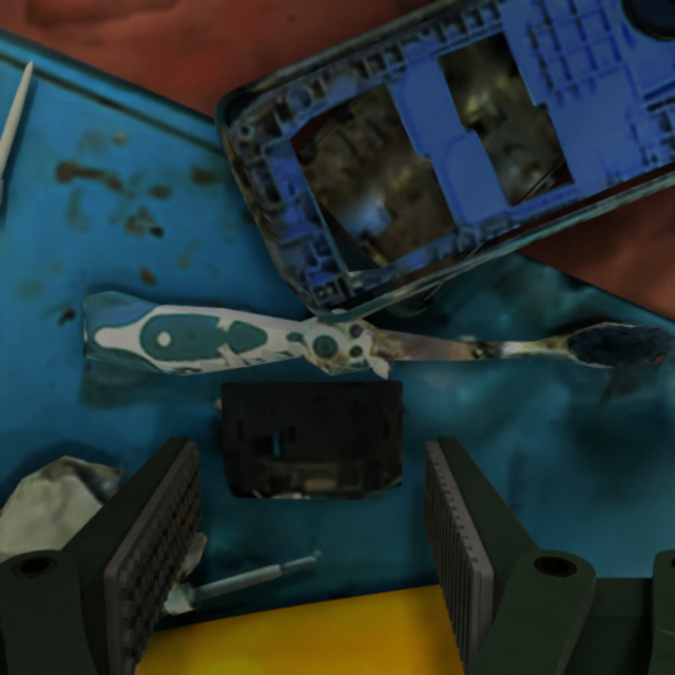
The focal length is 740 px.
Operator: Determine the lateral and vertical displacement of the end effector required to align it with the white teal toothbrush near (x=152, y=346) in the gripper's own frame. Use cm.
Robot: Left: 4.0 centimetres / up: 3.3 centimetres.
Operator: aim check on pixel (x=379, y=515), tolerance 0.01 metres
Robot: No.
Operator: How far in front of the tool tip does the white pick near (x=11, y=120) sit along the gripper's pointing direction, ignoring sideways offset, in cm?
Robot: 1.0 centimetres.
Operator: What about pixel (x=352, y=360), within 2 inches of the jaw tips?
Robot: Yes.
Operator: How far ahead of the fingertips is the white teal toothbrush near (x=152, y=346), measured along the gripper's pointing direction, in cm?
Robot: 0.6 centimetres.
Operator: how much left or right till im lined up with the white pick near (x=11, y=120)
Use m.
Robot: Left: 0.074 metres.
